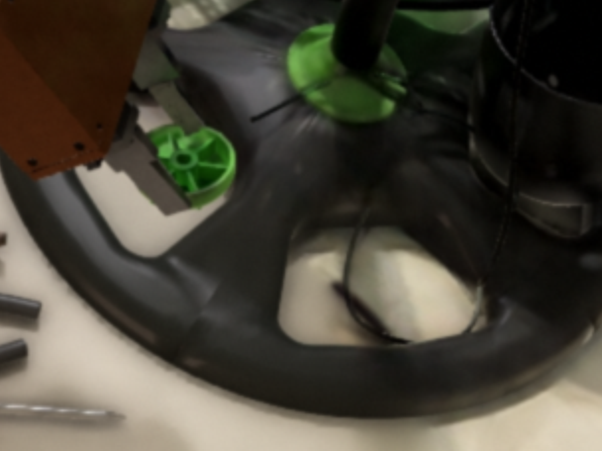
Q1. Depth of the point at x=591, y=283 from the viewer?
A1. 758 mm

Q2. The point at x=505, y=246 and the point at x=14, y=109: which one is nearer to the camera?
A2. The point at x=14, y=109

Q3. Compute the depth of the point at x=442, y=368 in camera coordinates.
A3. 695 mm

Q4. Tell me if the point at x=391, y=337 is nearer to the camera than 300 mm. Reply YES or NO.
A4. NO

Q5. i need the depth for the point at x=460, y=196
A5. 762 mm

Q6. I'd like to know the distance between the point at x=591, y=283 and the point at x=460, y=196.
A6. 112 mm

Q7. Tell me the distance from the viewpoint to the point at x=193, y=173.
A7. 576 mm

